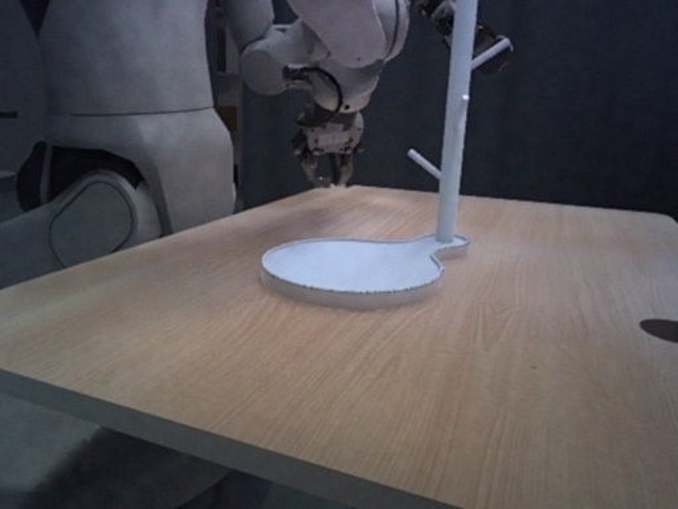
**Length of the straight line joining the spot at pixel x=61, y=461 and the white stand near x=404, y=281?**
49 centimetres.

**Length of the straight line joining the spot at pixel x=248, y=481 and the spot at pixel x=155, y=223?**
42 centimetres.

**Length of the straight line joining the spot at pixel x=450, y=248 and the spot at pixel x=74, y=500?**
52 centimetres.

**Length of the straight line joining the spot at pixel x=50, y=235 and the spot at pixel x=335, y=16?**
51 centimetres.

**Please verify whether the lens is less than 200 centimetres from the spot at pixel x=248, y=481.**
Yes.

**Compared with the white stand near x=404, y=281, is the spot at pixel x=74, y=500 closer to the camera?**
No.

